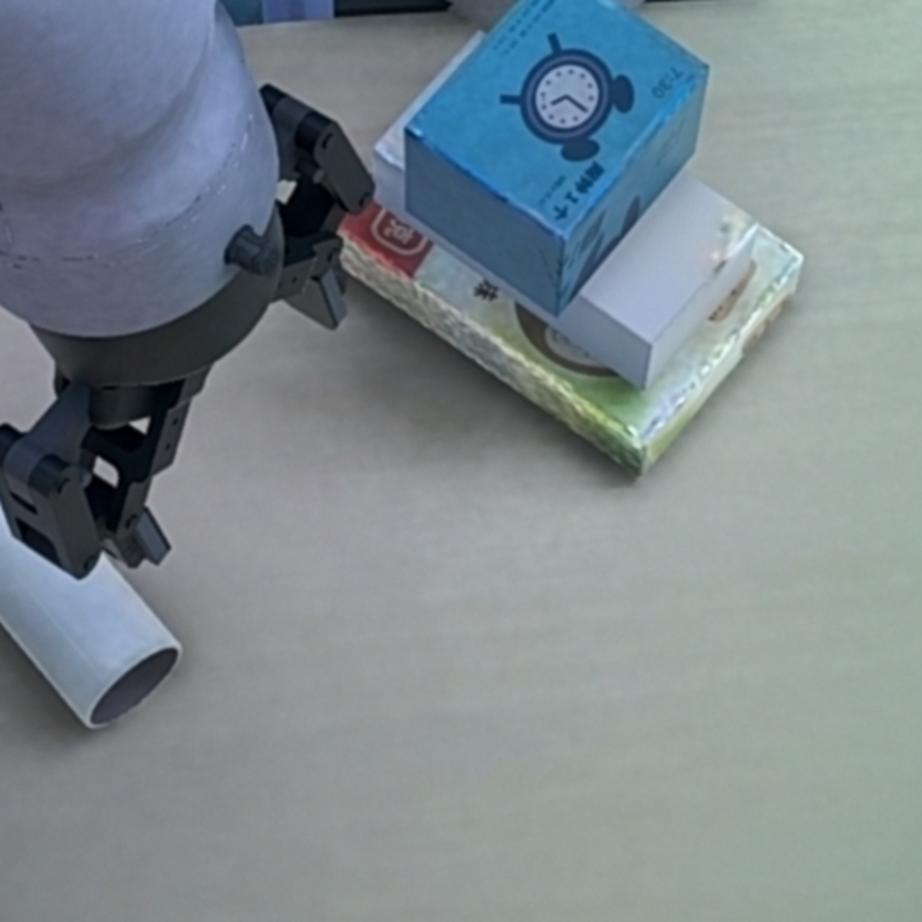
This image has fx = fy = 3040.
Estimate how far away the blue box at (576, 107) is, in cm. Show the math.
Actual span ~ 10.4 cm
Edge pixels: (459, 248), (648, 22)
Span in the image = sqrt((648 - 459)**2 + (248 - 22)**2) = 295 px
Distance from the camera = focal length * actual span / span in the image = 3040 * 10.4 / 295 = 107.2 cm
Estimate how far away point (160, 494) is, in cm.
113.8
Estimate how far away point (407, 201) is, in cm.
108.4
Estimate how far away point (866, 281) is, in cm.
116.0
